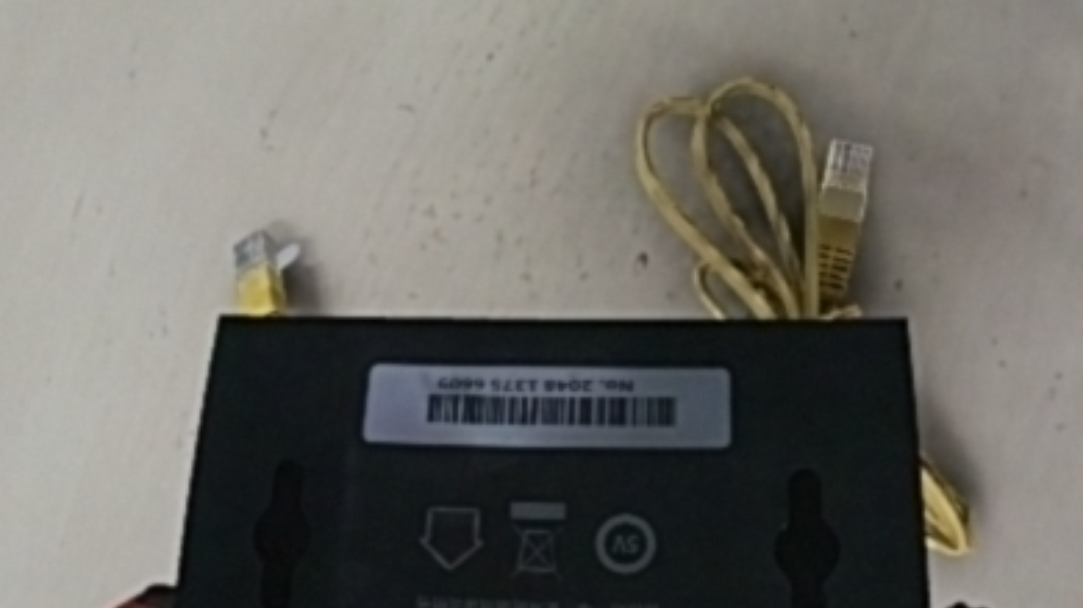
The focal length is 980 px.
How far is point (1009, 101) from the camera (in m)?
0.247
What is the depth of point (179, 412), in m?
0.247
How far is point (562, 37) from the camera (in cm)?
26.0
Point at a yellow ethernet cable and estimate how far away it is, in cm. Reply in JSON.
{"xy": [823, 267], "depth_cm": 22.9}
